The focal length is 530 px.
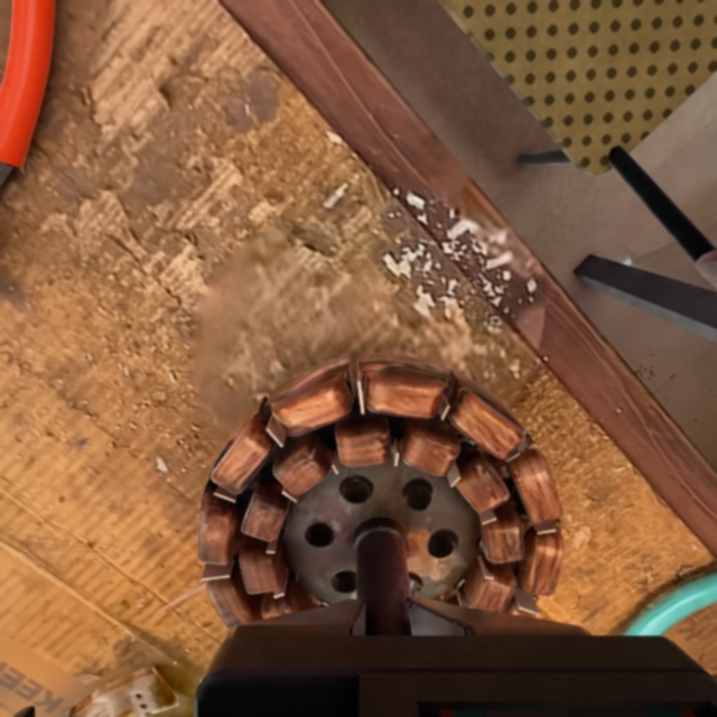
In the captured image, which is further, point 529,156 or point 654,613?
point 529,156

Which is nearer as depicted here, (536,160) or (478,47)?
(478,47)

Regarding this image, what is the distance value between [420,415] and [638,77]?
0.633 m

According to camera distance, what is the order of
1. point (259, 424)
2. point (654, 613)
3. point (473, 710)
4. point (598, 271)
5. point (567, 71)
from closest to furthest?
point (473, 710) < point (259, 424) < point (654, 613) < point (567, 71) < point (598, 271)

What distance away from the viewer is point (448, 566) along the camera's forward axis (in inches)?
7.62

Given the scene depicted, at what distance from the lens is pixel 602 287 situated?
3.070 ft

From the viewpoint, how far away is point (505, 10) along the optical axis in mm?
583

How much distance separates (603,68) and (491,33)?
0.136 metres

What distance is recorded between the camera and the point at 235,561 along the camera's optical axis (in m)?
0.193

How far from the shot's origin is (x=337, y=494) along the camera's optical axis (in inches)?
7.28

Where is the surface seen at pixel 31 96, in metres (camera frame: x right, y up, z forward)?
(-0.118, 0.095, 0.193)

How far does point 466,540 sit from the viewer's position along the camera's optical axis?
0.625 feet

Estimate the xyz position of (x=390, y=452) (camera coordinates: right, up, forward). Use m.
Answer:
(0.010, -0.030, 0.170)

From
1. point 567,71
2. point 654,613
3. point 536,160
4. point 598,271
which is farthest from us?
point 598,271

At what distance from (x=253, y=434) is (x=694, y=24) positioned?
0.709 metres

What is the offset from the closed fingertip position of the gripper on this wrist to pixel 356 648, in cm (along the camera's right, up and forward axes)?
(-0.8, 3.4, -7.6)

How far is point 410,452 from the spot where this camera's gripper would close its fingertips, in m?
0.049

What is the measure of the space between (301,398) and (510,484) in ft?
0.258

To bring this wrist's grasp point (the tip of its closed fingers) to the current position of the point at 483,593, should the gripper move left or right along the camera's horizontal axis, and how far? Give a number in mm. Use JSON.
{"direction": "right", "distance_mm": 35}

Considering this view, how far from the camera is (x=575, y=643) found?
0.245 ft

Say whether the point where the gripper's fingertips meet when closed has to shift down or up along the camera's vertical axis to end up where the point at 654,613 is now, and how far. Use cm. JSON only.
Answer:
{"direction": "down", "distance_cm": 6.2}

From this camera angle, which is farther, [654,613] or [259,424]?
[654,613]

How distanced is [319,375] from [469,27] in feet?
1.867

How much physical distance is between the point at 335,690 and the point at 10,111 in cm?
21.8

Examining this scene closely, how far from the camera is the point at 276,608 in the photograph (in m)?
0.186

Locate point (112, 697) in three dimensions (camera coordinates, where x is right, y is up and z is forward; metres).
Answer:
(-0.132, -0.182, 0.286)

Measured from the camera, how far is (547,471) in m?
0.173
